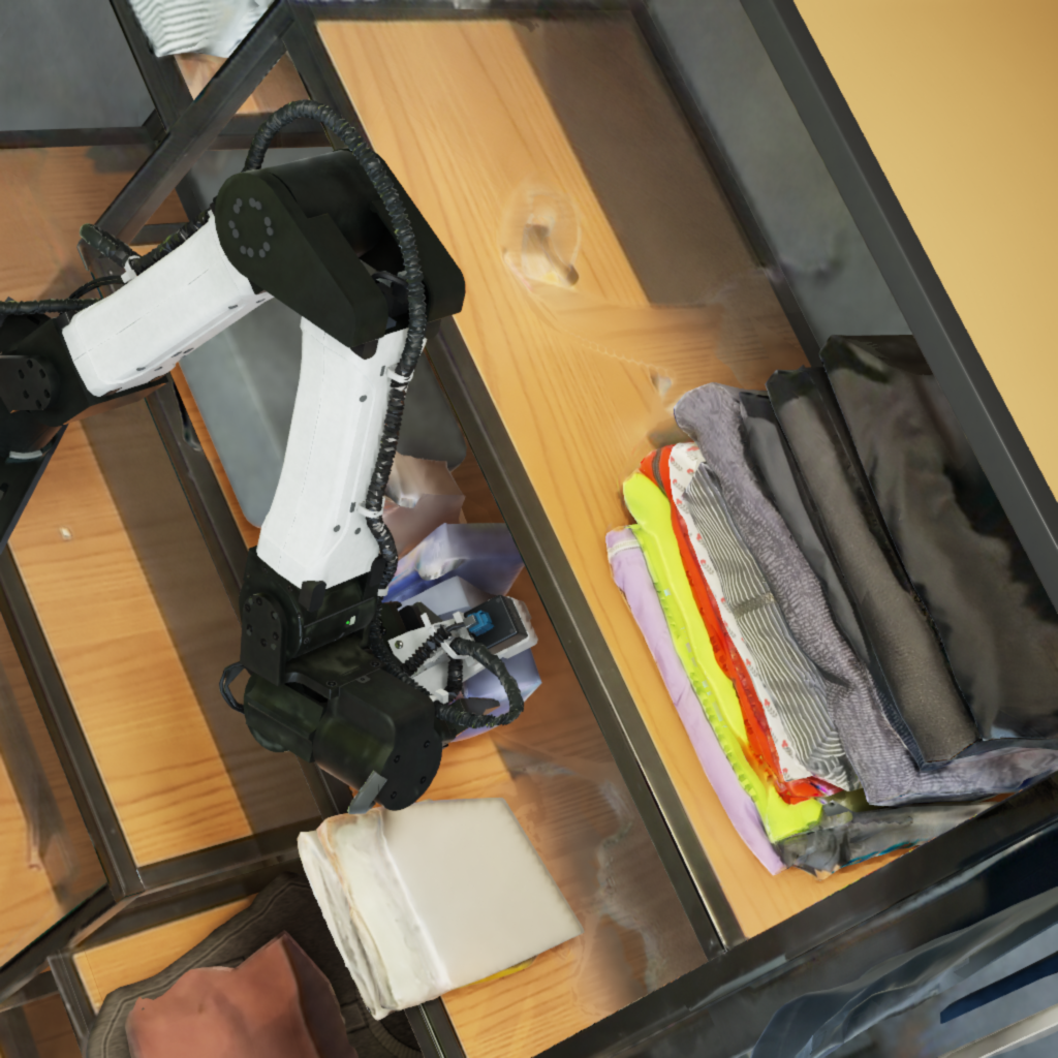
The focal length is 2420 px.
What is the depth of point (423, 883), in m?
1.660
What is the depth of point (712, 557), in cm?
151.3
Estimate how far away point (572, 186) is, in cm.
170.4
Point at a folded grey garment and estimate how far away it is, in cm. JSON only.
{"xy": [844, 696], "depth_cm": 145.6}
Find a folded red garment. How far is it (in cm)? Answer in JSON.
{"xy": [745, 689], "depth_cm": 150.1}
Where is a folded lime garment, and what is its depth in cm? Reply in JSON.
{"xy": [803, 811], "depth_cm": 149.1}
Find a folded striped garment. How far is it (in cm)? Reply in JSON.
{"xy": [822, 748], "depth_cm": 146.2}
